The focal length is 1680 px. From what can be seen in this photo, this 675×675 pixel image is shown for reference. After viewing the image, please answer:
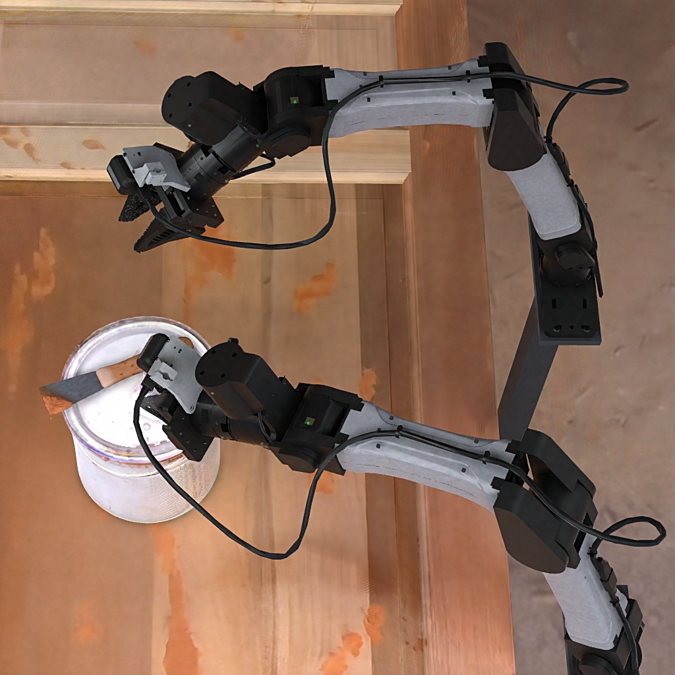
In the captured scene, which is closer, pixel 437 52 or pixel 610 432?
pixel 437 52

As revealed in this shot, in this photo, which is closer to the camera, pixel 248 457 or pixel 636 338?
pixel 248 457

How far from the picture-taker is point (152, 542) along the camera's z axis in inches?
80.16

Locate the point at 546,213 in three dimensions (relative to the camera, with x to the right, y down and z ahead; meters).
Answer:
(0.253, -0.150, 2.031)

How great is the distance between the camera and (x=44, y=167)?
2.265 metres

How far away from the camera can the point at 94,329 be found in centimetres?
216.5

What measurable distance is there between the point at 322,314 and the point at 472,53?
52.61 inches

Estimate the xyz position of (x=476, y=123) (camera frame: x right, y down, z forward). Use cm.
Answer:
(15.2, -23.3, 183.0)

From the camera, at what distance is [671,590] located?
289.9 cm

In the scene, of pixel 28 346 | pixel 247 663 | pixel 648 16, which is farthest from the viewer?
pixel 648 16

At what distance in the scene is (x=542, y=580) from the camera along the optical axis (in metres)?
2.894

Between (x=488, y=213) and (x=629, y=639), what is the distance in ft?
4.881

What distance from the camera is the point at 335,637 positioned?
6.539 ft

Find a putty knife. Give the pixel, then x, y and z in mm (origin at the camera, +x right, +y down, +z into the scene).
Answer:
(58, 393), at (-314, 64, 1893)

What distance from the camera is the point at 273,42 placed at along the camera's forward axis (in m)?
2.391

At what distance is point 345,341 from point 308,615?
0.372 metres

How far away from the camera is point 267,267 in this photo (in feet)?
7.282

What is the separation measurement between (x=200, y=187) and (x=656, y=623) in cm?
139.3
